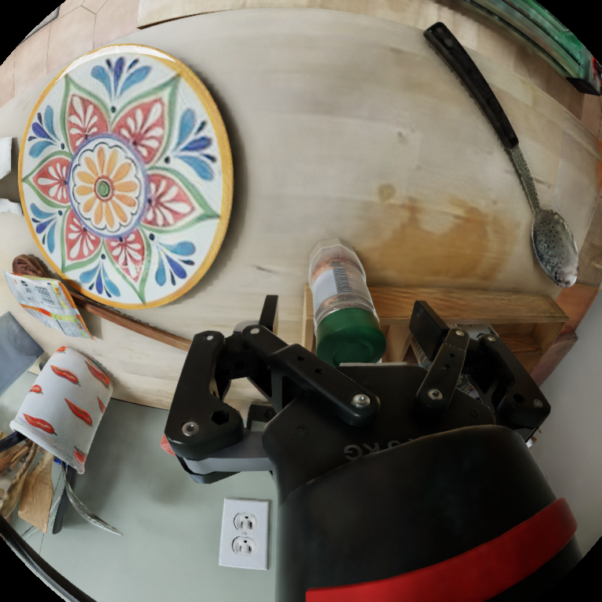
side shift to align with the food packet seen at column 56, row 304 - Left 13 inches.
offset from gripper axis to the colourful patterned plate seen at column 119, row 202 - Left 8 inches, then up 3 inches.
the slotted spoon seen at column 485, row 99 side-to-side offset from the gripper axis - Right 5 inches.
